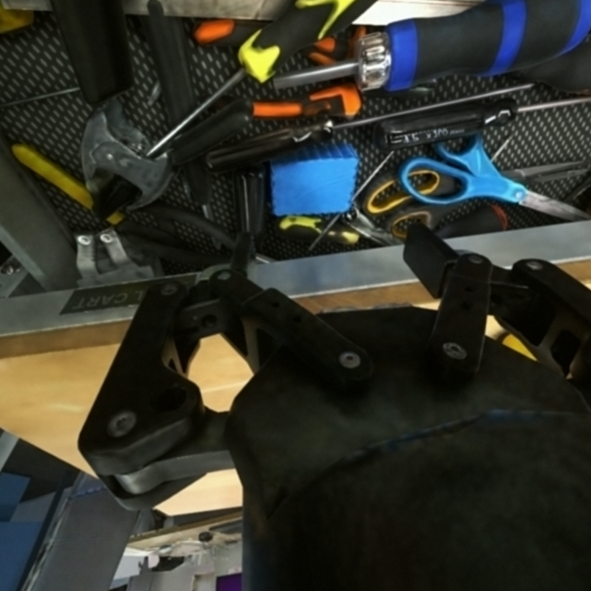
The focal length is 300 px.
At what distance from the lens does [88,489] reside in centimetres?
116.4

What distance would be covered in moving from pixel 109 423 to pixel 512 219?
0.363 metres

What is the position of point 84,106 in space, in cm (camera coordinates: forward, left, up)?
(19.5, 14.4, 13.1)

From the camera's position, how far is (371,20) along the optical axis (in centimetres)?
16.5

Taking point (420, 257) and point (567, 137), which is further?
point (567, 137)

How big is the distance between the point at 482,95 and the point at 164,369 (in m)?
0.253

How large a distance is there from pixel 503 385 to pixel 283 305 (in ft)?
0.189

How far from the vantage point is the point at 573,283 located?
100mm

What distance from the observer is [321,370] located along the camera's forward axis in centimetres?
7.4

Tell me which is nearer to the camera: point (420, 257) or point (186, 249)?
point (420, 257)

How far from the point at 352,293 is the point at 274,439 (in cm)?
14.8

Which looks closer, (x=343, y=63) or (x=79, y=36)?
(x=79, y=36)

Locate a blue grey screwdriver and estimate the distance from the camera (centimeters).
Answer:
[548,14], 14.6 centimeters

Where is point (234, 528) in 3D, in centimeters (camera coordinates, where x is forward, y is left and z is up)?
(165.2, 30.8, -116.3)

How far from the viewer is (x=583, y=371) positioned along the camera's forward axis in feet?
0.255

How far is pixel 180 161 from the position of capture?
7.35 inches

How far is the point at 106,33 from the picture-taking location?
0.443ft

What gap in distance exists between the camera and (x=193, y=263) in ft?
0.857
